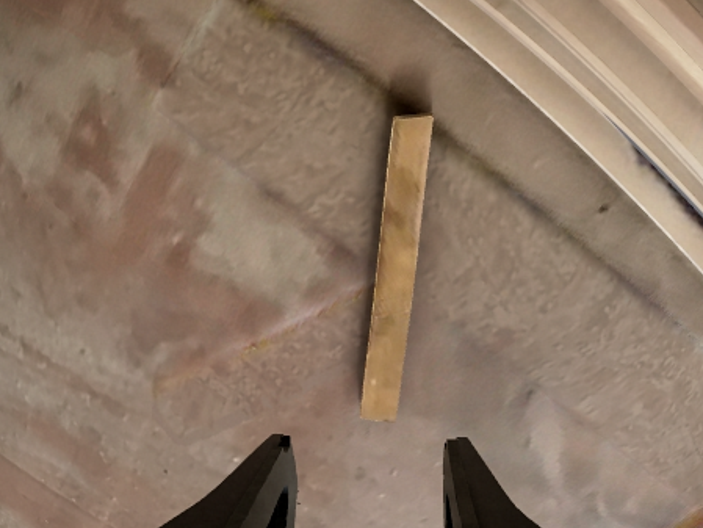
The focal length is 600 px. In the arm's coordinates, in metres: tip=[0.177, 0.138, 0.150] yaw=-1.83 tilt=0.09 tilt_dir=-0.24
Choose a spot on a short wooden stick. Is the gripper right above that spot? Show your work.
Short wooden stick: at (390, 248)
Where the gripper would land: (378, 342)
Error right in the picture ≈ 0.004 m
Error up in the picture ≈ 0.031 m
Picture right, in the arm's axes = (cos(yaw), sin(yaw)) = (cos(-1.83), sin(-1.83)) = (-0.256, -0.967)
Picture up, in the arm's axes = (-sin(yaw), cos(yaw)) = (0.967, -0.256)
Move = error right * picture right + error up * picture up = 0.004 * (-0.256, -0.967) + 0.031 * (0.967, -0.256) = (0.029, -0.012) m
Goal = tip + move = (0.177, 0.138) + (0.029, -0.012) = (0.206, 0.126) m
Distance to move = sqrt(0.029^2 + (-0.012)^2) = 0.031 m
Lined up (within 0.02 m)? 0.031 >= 0.02, so no
